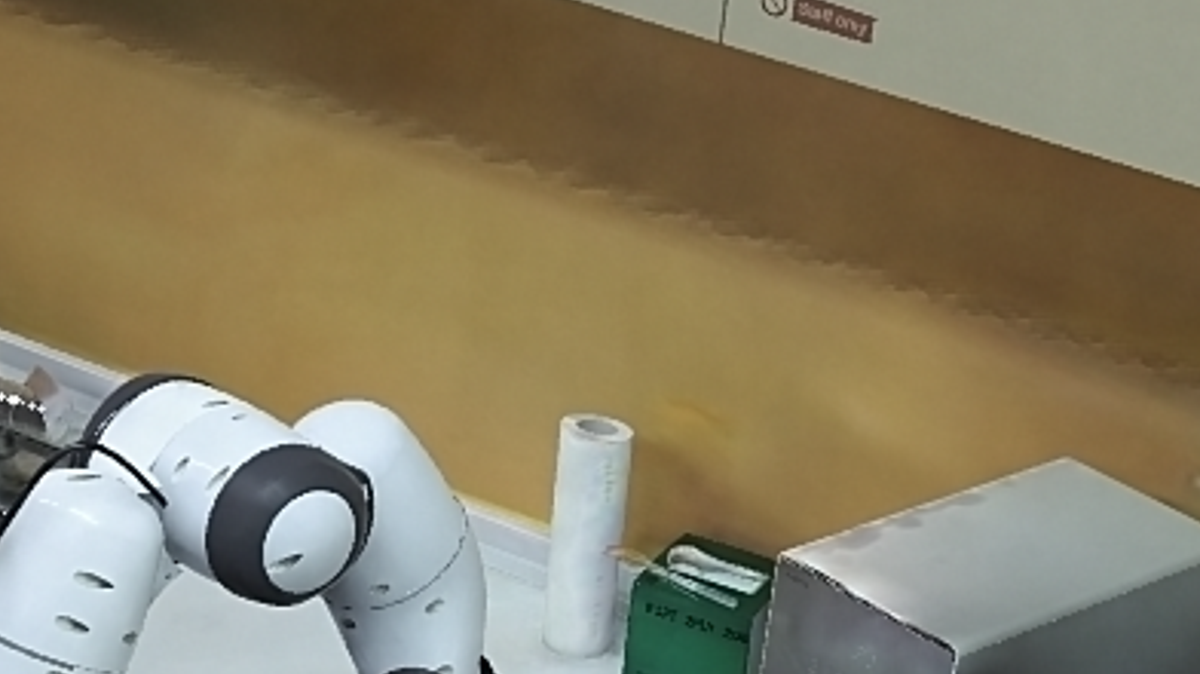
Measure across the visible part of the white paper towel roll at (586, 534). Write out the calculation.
Actual size: about 22.1 cm
Edge pixels: (575, 658), (598, 416)
Size in pixels = sqrt((598 - 575)^2 + (658 - 416)^2) = 243 px
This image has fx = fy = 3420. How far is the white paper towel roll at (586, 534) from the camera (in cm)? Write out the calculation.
Distance from the camera = focal length * actual size / size in pixels = 3420 * 22.1 / 243 = 311.0 cm
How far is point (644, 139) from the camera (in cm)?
300.3
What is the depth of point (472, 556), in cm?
230.2
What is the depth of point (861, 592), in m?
2.429
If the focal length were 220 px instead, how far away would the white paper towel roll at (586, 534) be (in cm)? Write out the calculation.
Distance from the camera = focal length * actual size / size in pixels = 220 * 22.1 / 243 = 20.0 cm
